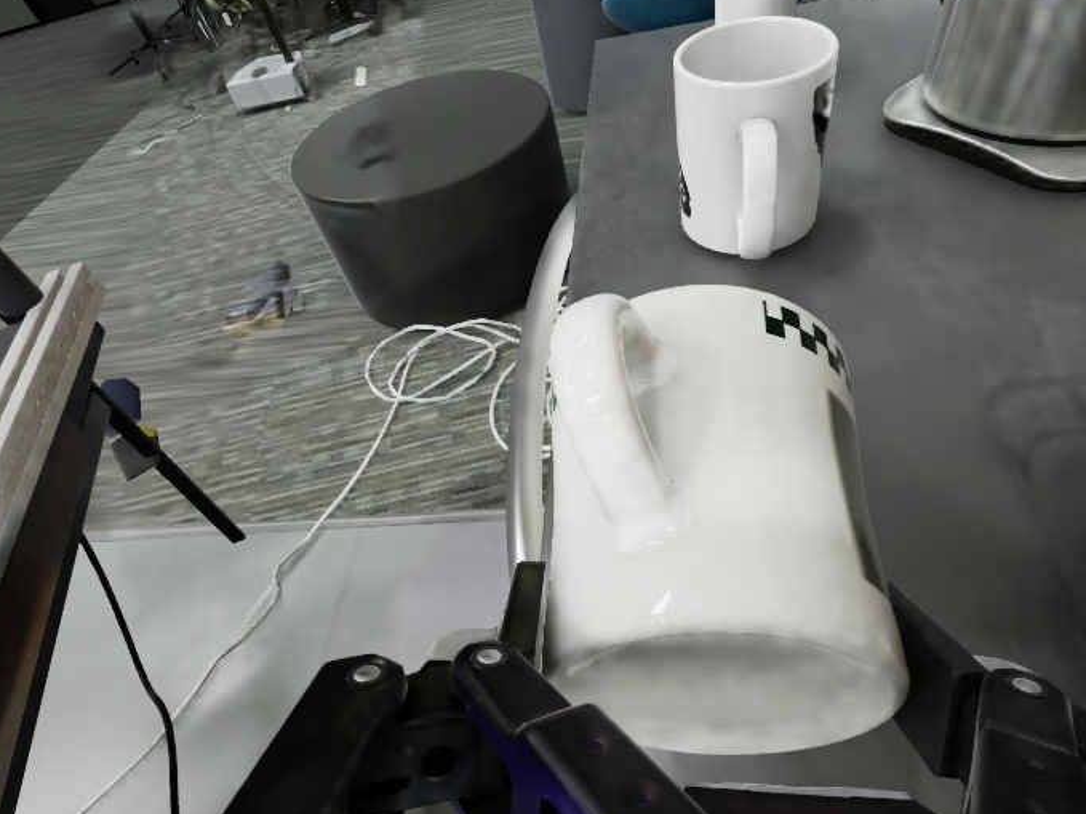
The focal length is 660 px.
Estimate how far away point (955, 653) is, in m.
0.121
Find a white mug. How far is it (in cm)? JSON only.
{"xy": [693, 520], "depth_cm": 12.3}
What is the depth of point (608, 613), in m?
0.119
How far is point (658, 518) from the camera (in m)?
0.122
